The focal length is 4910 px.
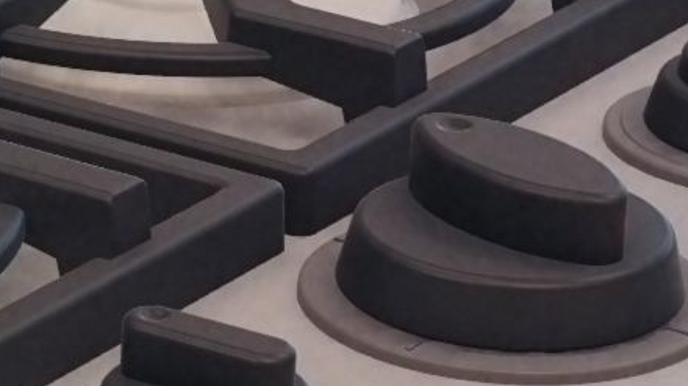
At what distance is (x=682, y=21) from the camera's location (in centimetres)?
78.6

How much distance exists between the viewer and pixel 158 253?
25.93 inches

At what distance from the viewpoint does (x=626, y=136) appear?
2.401 feet

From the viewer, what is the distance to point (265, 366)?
0.596 meters

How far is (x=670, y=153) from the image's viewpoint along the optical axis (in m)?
0.725

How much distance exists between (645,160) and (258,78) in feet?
0.204

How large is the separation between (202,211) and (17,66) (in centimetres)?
8.2

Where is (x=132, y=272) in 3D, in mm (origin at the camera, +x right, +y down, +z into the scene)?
(-28, 11, 653)

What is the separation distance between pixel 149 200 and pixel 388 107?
4.4 cm

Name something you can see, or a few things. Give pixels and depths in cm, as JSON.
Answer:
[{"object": "knob", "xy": [465, 219], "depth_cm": 66.4}]

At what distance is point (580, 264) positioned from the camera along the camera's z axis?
2.152 feet

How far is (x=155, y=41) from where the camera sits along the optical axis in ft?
2.457

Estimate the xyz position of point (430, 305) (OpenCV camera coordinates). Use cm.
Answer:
(1.2, 1.5, 65.3)

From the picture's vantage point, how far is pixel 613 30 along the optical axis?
76.5 centimetres
